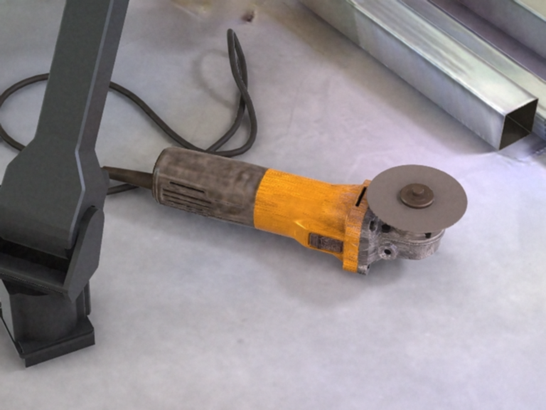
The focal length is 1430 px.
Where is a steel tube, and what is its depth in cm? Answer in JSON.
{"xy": [480, 95], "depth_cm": 139.4}
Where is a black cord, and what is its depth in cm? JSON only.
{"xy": [232, 42], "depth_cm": 145.7}
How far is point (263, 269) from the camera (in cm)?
127.4
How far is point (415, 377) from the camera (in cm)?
118.8
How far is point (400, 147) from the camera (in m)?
1.405
